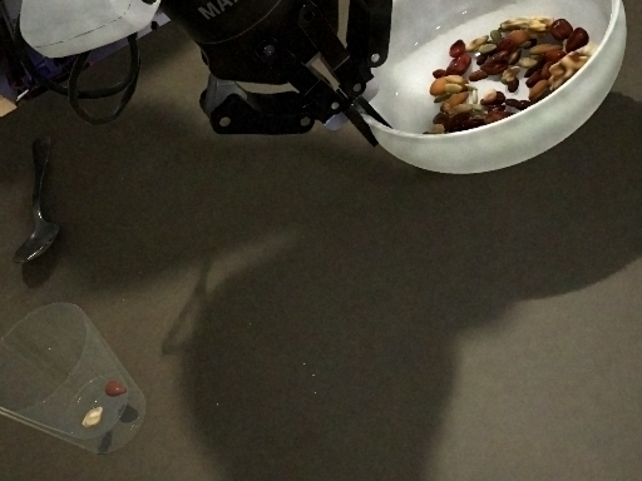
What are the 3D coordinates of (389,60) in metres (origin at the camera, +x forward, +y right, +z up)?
(0.549, 0.045, 0.117)

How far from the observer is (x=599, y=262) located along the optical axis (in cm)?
47.8

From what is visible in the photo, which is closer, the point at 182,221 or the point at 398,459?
the point at 398,459

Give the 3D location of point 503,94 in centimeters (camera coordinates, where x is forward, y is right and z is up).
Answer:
(51.7, 11.2, 9.0)

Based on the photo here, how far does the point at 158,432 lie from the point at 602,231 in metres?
0.300

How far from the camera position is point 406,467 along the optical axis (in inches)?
17.68

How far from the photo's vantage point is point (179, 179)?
69.1 cm

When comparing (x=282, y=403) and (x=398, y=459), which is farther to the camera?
(x=282, y=403)

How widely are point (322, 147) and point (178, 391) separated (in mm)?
215

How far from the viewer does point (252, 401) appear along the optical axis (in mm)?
519

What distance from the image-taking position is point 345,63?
0.452 meters

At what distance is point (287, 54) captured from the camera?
1.409ft

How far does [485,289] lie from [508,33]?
17.2 centimetres

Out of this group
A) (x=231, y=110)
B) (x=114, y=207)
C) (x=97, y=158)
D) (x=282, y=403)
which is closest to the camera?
(x=231, y=110)

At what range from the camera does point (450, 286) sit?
511 millimetres

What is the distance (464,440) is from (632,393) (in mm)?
89

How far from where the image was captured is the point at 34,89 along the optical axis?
956 mm

